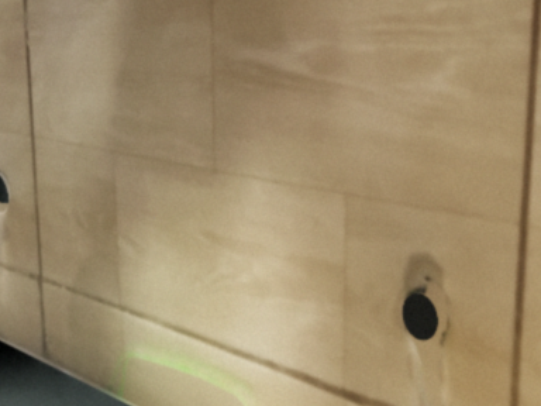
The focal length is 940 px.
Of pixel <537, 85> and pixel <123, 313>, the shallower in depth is pixel <537, 85>.
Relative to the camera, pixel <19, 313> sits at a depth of 955 mm.
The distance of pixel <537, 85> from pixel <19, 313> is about 637 mm.
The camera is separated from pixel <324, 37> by 586 mm.
